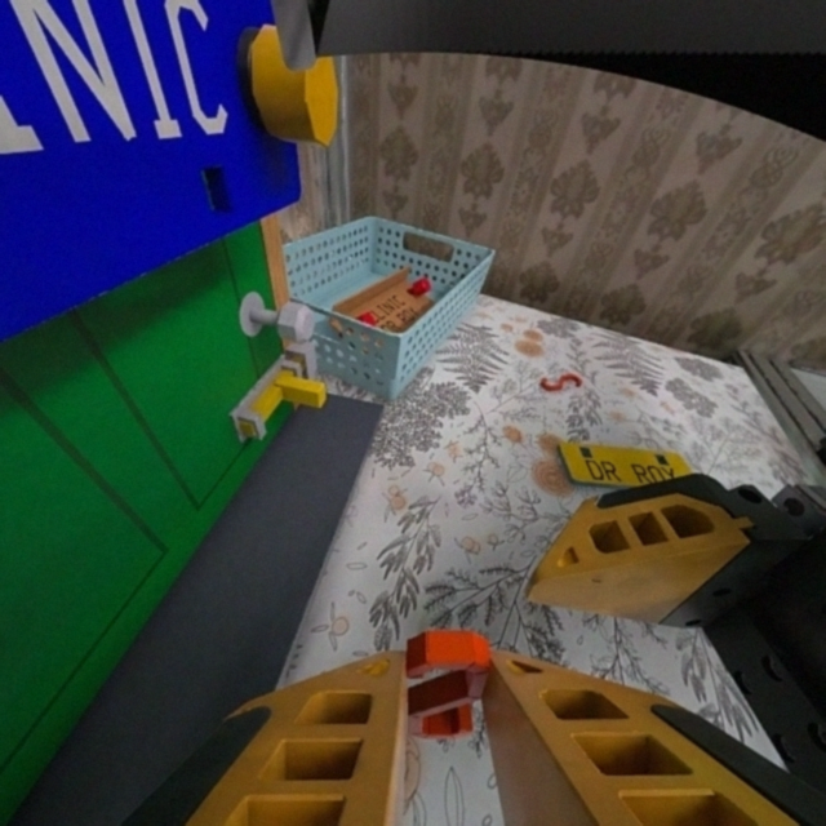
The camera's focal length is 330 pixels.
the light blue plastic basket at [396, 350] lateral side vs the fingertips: left
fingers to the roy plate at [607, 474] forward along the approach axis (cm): 21.5
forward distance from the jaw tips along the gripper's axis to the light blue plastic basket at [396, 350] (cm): 20.9
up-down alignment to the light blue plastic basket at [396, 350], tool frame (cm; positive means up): 10.5
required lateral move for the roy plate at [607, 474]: right
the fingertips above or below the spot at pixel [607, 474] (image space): below
